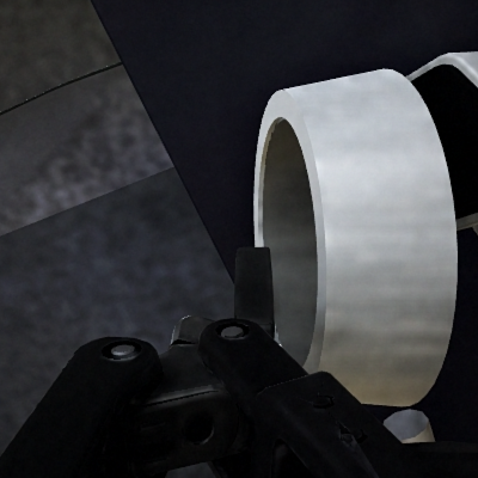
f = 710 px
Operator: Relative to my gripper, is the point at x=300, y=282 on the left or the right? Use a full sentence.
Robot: To line up with the point at x=300, y=282, the gripper must shift left.
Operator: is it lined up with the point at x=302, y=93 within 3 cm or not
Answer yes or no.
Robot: No
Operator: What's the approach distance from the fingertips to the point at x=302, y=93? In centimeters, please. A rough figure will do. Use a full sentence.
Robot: In the gripper's forward direction, the gap from the tips to the point at x=302, y=93 measures 2 cm.
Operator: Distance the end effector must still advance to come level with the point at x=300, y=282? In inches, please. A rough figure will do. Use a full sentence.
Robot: Measured along the approach axis, the fingertips are short of the point at x=300, y=282 by 2 in.
